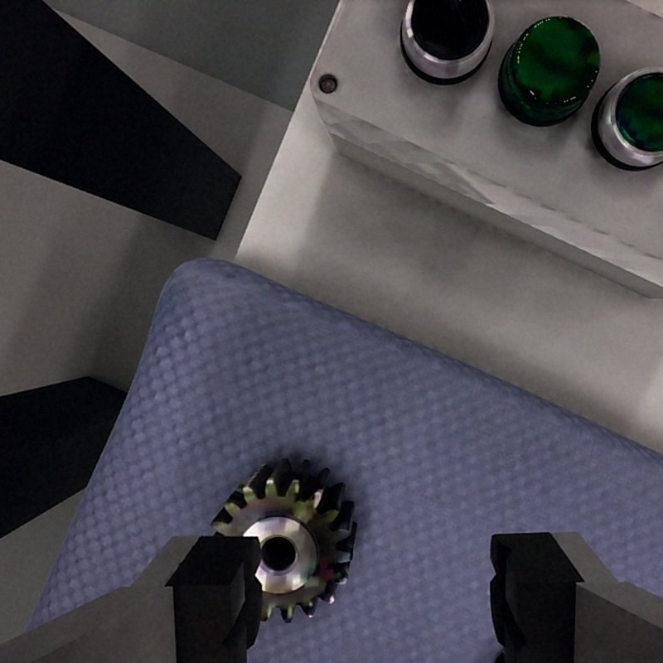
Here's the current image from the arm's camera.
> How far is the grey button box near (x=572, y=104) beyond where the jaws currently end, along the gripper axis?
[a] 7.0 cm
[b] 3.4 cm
a
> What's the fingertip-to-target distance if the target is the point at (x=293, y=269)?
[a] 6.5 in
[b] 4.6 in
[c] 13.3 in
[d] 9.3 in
a
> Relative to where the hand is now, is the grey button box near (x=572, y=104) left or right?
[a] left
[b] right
b
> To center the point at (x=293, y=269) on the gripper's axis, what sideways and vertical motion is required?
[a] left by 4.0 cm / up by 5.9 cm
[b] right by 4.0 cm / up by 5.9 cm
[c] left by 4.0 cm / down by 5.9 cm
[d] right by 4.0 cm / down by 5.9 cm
a
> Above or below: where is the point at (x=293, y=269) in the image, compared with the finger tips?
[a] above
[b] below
a
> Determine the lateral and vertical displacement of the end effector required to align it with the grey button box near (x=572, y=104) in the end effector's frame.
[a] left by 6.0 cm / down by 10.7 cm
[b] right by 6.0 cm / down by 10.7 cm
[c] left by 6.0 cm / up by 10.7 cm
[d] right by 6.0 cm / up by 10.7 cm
d
